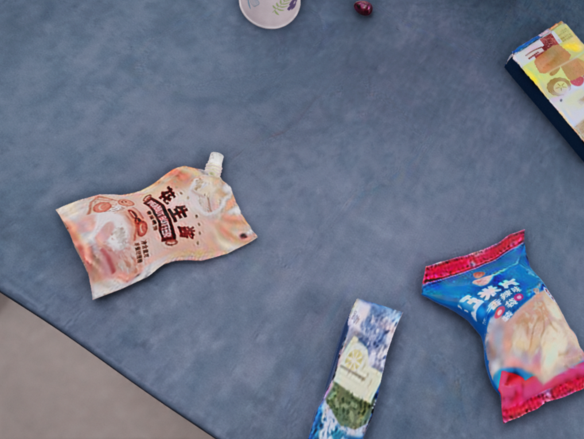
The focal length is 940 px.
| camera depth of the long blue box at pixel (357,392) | 37 inches |
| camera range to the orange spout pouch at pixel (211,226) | 40 inches |
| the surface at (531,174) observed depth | 43 inches |
